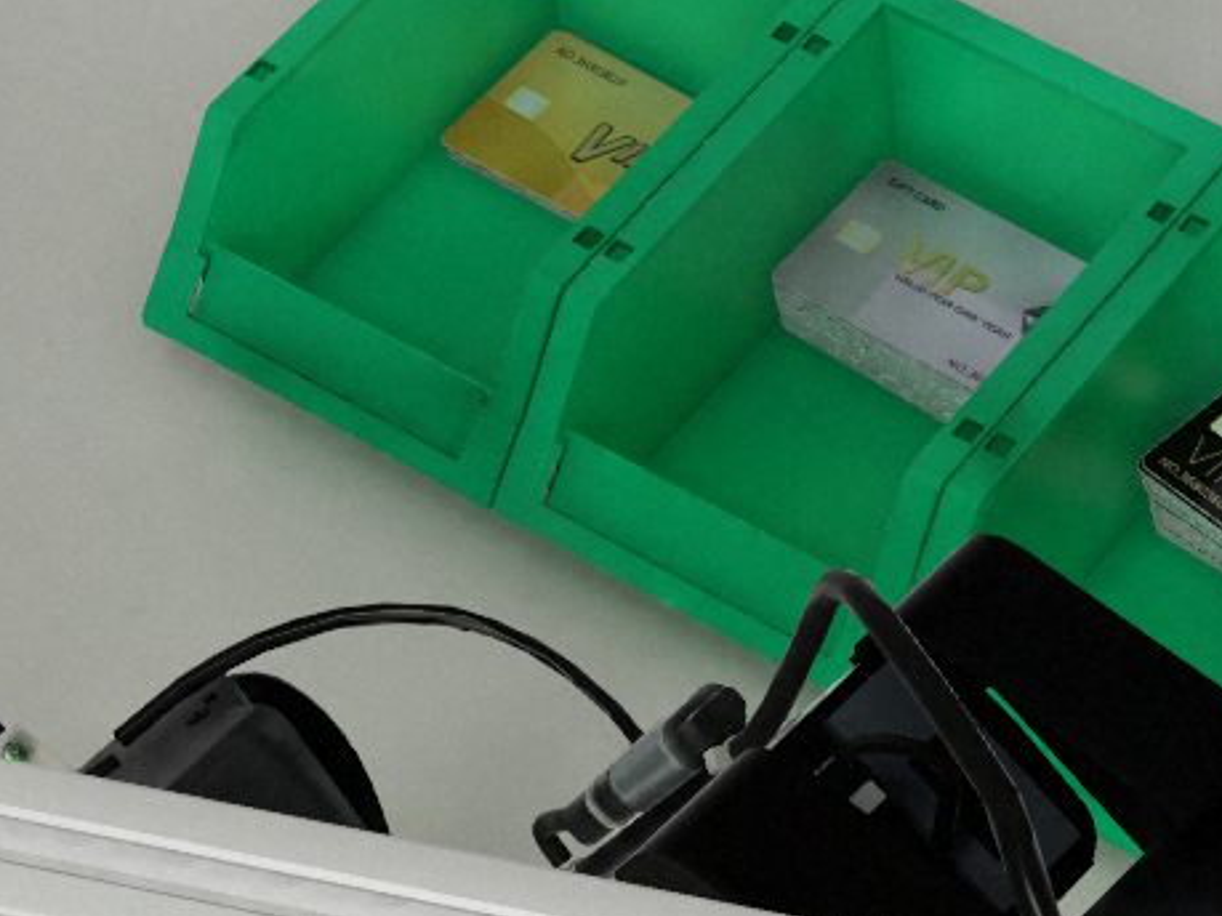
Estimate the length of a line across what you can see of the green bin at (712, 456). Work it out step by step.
Actual size ≈ 18.7 cm
Edge pixels: (629, 585), (1037, 39)
Size in pixels = √((1037 - 629)² + (585 - 39)²) = 682 px
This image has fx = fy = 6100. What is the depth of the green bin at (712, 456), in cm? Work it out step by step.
Distance = focal length · actual size / size in pixels = 6100 · 18.7 / 682 = 167.3 cm
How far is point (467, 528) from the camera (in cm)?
164.8
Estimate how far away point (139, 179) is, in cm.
174.4
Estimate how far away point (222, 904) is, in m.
0.649
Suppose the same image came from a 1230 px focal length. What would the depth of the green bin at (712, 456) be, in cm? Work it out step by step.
Distance = focal length · actual size / size in pixels = 1230 · 18.7 / 682 = 33.7 cm
